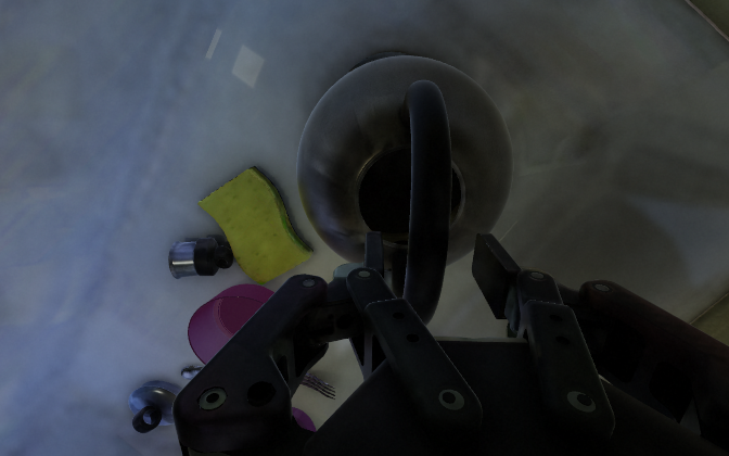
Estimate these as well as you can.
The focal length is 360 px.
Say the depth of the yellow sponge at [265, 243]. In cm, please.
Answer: approximately 38.7 cm
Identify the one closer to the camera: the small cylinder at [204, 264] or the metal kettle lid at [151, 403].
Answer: the small cylinder
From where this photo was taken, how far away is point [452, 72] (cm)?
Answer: approximately 26.3 cm
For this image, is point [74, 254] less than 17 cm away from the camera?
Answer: no
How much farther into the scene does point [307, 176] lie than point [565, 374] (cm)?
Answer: approximately 19.8 cm
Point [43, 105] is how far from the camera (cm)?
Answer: approximately 24.0 cm
